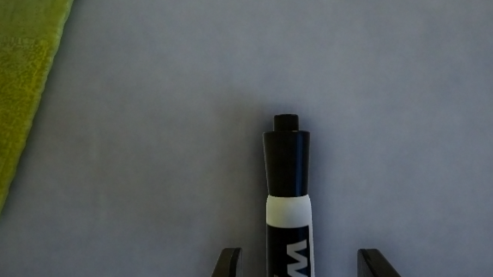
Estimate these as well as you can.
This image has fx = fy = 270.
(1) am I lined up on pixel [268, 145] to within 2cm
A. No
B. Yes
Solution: A. No
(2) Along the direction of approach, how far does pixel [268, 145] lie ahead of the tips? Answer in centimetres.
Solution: 0.9cm
